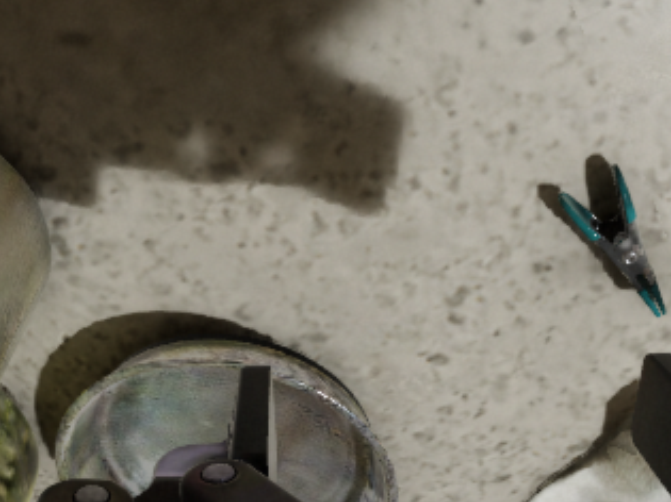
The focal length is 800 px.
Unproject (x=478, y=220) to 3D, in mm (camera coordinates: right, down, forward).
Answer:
(46, -10, 254)

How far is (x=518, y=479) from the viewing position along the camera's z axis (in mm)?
318

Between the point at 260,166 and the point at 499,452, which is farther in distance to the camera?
the point at 499,452

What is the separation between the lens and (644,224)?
0.251 metres

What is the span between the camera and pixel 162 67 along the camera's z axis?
232mm

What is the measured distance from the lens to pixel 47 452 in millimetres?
325

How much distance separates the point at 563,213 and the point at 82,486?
18.7cm

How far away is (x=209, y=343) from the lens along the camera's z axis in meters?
0.274

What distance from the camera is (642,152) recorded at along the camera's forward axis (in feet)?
0.780

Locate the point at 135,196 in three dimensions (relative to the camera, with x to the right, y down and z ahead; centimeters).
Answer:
(-6.6, -1.8, 25.6)

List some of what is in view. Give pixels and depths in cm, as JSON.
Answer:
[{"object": "small clip", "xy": [625, 254], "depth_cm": 23.9}]

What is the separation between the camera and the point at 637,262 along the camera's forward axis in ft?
0.789

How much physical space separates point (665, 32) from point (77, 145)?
18.6cm

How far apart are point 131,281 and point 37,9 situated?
101 mm

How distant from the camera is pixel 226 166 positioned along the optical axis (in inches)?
9.80

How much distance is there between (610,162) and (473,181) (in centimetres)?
4.4
